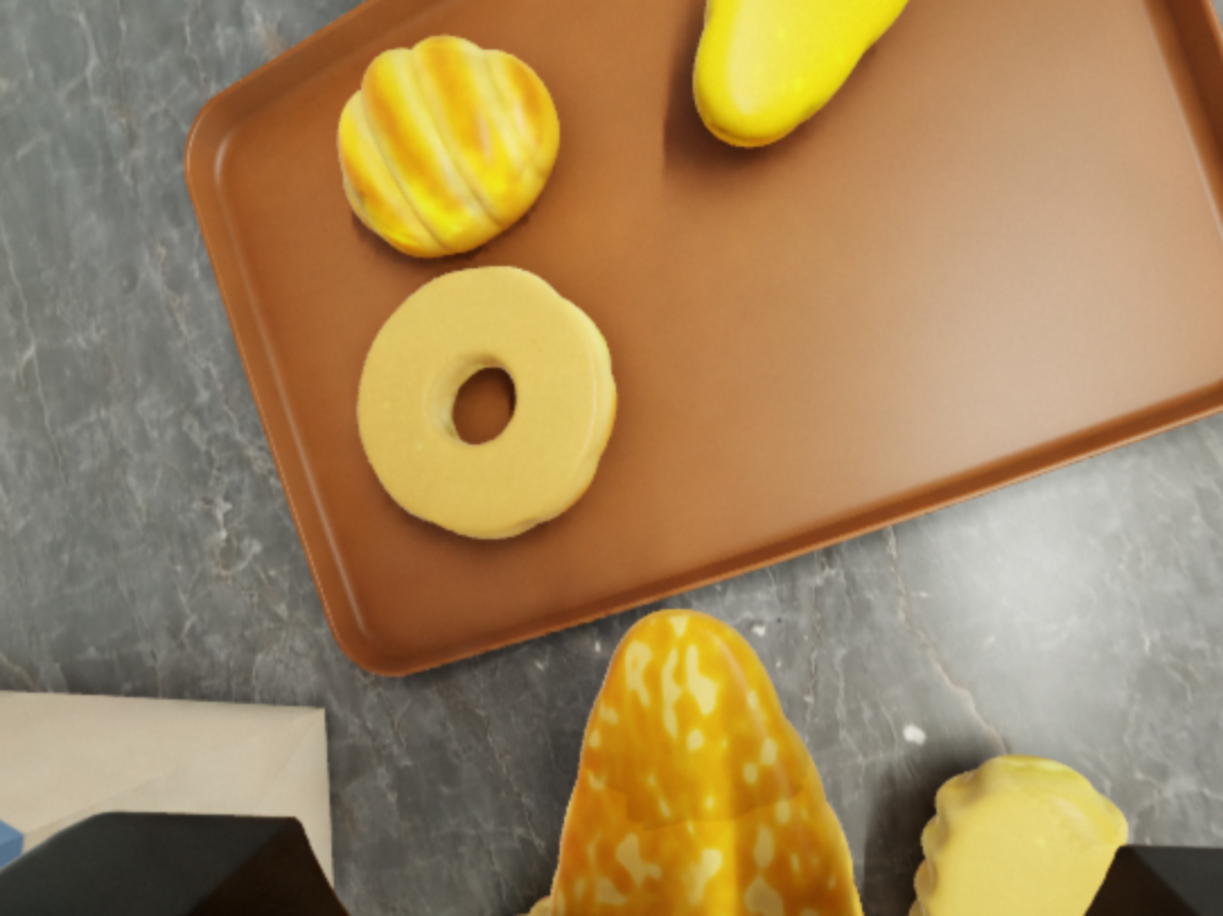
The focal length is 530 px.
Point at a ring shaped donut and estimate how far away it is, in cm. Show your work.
Pixel: (578, 380)
Edges: (437, 523), (536, 275)
Apparent size = √((536 - 437)² + (523 - 275)²) = 267 px
Actual size ≈ 10.0 cm
Distance from the camera = focal length × actual size / apparent size = 530 × 10.0 / 267 = 19.9 cm
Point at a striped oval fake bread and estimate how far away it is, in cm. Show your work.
Pixel: (477, 125)
Edges: (388, 242), (500, 52)
Apparent size = √((500 - 388)² + (242 - 52)²) = 221 px
Actual size ≈ 8.0 cm
Distance from the camera = focal length × actual size / apparent size = 530 × 8.0 / 221 = 19.2 cm
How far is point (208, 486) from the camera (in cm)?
25.3
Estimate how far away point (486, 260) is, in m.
0.222
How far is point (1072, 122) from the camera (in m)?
0.184
